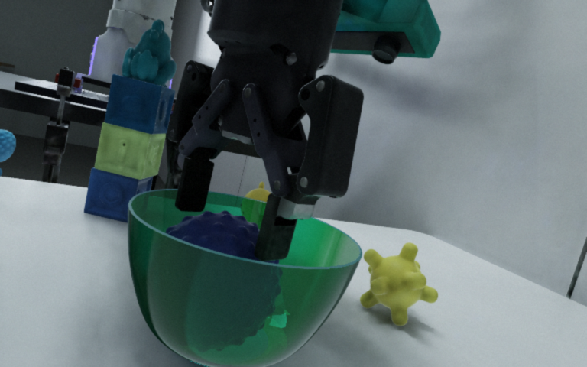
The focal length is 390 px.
Query: Work out how far the teal toy at <154, 63> is from the yellow knobbed toy at <391, 282>. [millimetres] Leave out the unit.
Result: 329
Query: Find the true width of the dark blue block at <150, 118>. [millimetres] Leave out the unit.
Result: 73
